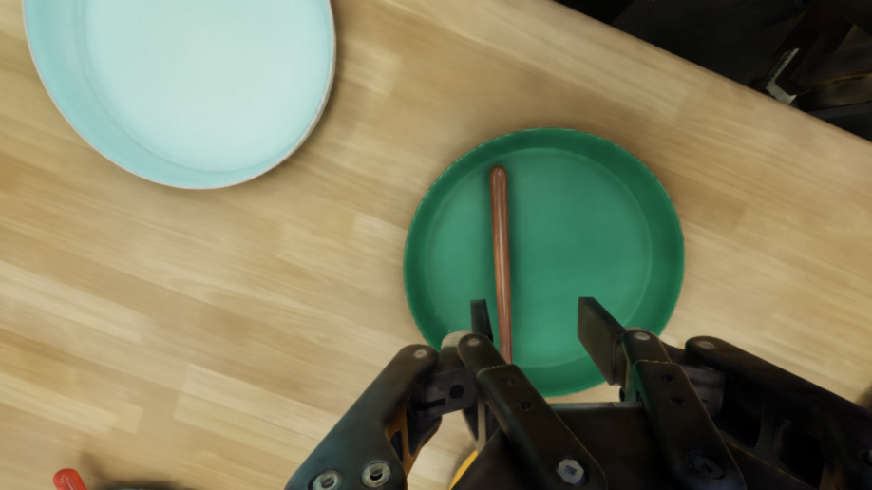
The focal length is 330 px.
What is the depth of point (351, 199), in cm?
23.6
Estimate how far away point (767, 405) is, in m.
0.091
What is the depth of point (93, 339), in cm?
25.8
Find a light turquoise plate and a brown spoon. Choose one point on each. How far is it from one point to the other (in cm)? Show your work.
Light turquoise plate: pixel (198, 11), depth ≈ 21.4 cm
Brown spoon: pixel (499, 184), depth ≈ 22.0 cm
Offset in the image plane ≈ 22.3 cm
Depth offset = 22.0 − 21.4 = 0.6 cm
Total distance = √(offset in the image plane² + depth offset²) = √(22.3² + 0.6²) = 22.3 cm
